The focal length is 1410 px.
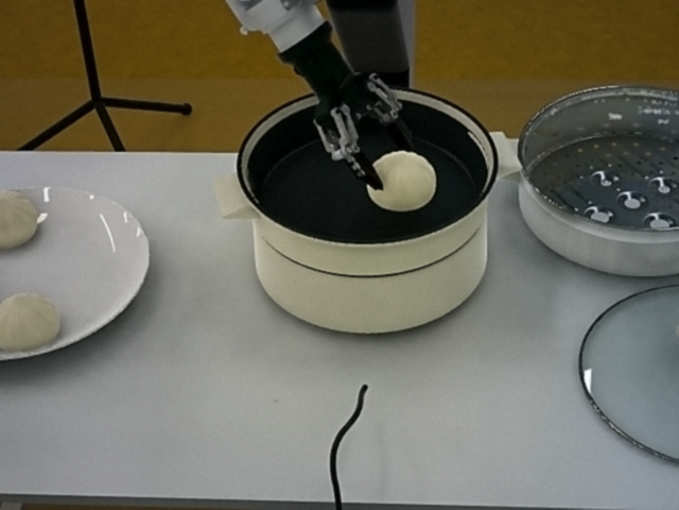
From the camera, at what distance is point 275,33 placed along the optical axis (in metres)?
1.537

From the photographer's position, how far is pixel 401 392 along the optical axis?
5.070 ft

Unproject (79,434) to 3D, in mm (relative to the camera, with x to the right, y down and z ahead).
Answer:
(-281, 193, 1518)

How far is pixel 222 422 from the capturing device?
1.522 metres

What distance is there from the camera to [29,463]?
4.881 feet

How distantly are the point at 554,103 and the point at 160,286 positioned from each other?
0.557m

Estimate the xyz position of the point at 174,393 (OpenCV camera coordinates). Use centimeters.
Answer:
(-18.2, 15.3, 155.8)

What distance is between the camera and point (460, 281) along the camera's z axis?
5.303ft

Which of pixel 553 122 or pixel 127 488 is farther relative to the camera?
pixel 553 122

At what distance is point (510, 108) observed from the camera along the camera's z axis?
3241 mm

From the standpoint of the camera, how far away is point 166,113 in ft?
10.776

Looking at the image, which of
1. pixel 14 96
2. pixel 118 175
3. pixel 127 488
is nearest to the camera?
pixel 127 488

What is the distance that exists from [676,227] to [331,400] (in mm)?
446

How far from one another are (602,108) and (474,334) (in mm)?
422

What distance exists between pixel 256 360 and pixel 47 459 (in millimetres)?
257

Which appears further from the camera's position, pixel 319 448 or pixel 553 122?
pixel 553 122

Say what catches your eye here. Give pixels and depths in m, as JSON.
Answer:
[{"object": "white baozi", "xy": [410, 173], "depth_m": 1.569}, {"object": "silver steamer basket", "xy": [649, 125], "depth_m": 1.870}, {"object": "cream electric pot", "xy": [393, 313], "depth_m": 1.591}]

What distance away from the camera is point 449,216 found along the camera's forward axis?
1.628 metres
